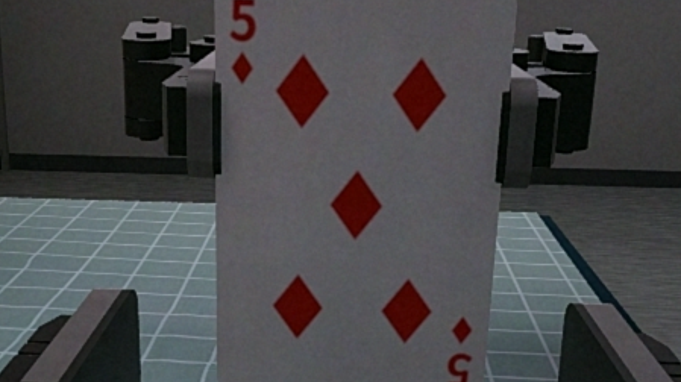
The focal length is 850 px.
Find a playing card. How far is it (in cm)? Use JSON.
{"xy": [366, 256], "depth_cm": 16.7}
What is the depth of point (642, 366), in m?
0.120
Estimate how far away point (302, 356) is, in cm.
17.4
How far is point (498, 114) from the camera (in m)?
0.160
